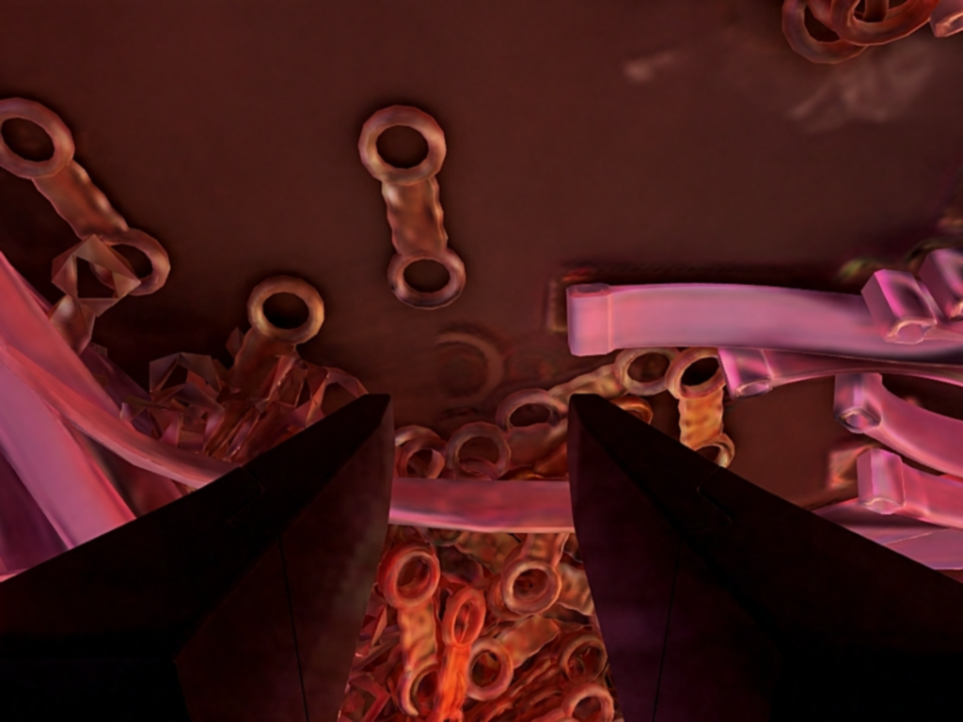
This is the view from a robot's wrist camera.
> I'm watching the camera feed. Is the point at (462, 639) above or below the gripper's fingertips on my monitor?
below
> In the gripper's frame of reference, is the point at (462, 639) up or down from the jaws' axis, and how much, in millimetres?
down: 157 mm
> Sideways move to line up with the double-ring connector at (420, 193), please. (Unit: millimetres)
left: 15 mm
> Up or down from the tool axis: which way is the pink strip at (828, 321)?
down
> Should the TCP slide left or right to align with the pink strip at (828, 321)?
right
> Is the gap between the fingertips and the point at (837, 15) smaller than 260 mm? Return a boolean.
true
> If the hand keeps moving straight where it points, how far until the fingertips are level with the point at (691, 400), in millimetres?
111 mm
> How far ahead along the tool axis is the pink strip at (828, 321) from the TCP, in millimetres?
104 mm
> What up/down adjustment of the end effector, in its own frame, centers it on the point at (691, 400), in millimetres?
down: 72 mm
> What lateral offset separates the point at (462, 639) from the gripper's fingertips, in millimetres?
left: 6 mm
